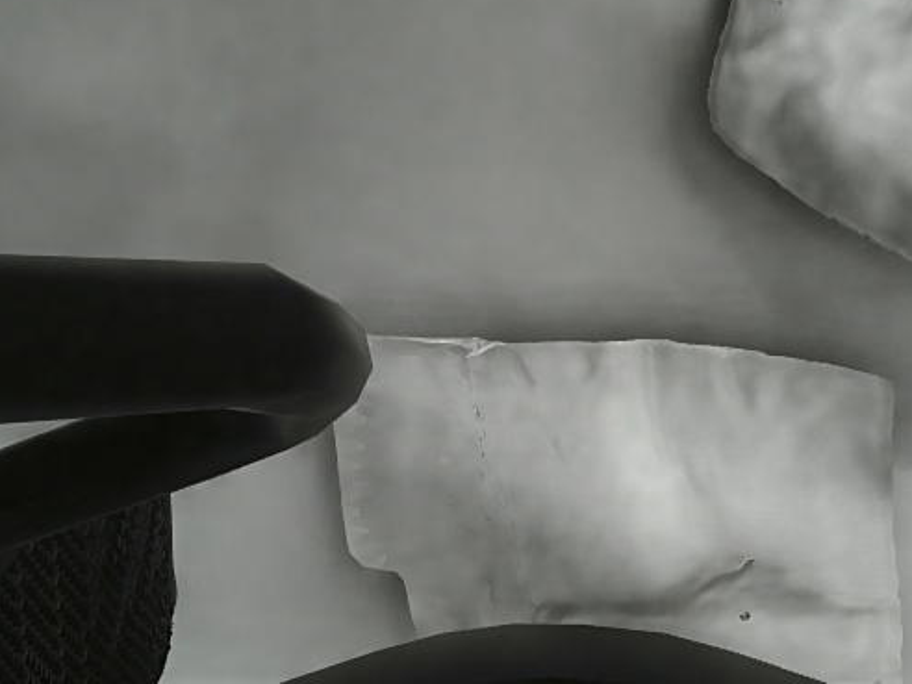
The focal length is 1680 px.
Prompt: What is the forward (approach-axis) distance from the jaw tips to the spot at (658, 462)? Reply in plain English.
Response: 1.3 cm along the approach axis.

Prompt: What is the spot at (812, 282)'s position relative to the fingertips, in the tool frame? Reply in plain English.
Response: The move is 2.7 cm right, 2.6 cm up and 1.3 cm forward.

Prompt: How far should you strafe to line up with the spot at (658, 462)? Reply in plain English.
Response: Close to 0.9 cm right.

Prompt: Compute the up-down displacement of the spot at (658, 462) from the gripper's pointing axis in the gripper's own frame. Reply in plain English.
Response: The spot at (658, 462) is 0.4 cm up.

